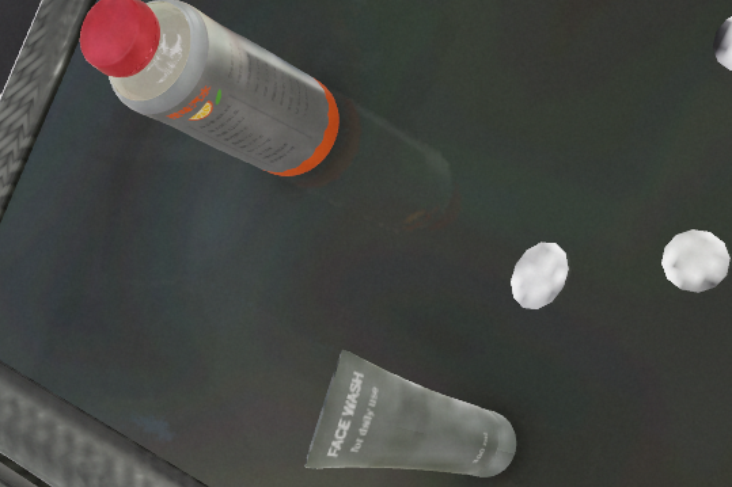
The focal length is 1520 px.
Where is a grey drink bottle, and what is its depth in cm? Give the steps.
Position in the image: (203, 80)
Endpoints: (205, 142), (254, 43)
Span in the image = √((254 − 205)² + (142 − 43)²) = 110 px
Real span ≈ 5.8 cm
Distance from the camera = focal length × real span ÷ span in the image = 1520 × 5.8 ÷ 110 = 80.1 cm
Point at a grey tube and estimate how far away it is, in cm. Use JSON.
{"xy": [382, 425], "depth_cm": 66.8}
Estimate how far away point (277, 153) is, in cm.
82.6
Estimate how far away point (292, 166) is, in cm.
84.4
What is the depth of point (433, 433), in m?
0.694
